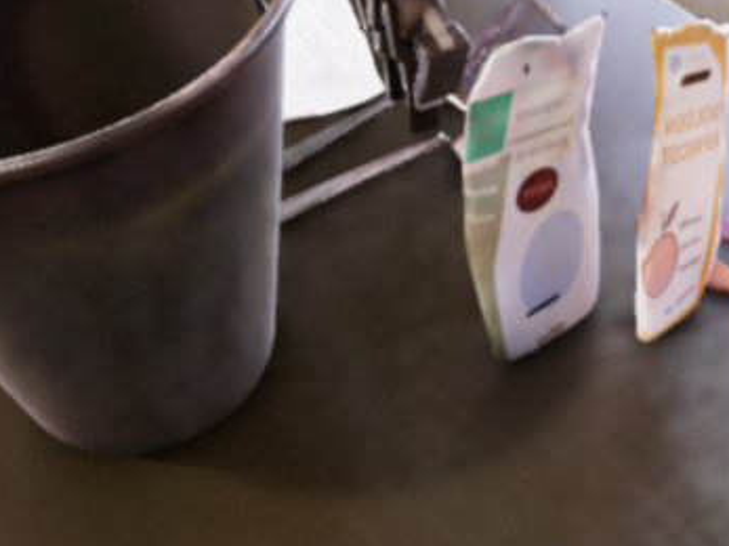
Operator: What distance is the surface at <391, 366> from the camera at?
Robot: Looking through the camera, the surface at <391, 366> is about 667 millimeters away.
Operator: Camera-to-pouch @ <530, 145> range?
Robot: The pouch @ <530, 145> appears at a camera distance of 564 millimeters.
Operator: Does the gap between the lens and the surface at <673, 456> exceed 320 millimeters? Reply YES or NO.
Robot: YES
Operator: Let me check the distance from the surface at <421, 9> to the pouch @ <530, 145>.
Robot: Between the surface at <421, 9> and the pouch @ <530, 145>, the distance is 130 millimeters.
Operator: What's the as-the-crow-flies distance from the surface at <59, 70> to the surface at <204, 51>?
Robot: The 3D distance between the surface at <59, 70> and the surface at <204, 51> comes to 96 millimeters.
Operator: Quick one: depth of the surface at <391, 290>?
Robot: The image puts the surface at <391, 290> at a depth of 709 millimeters.
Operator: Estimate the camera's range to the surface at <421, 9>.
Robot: The distance from the camera to the surface at <421, 9> comes out to 641 millimeters.
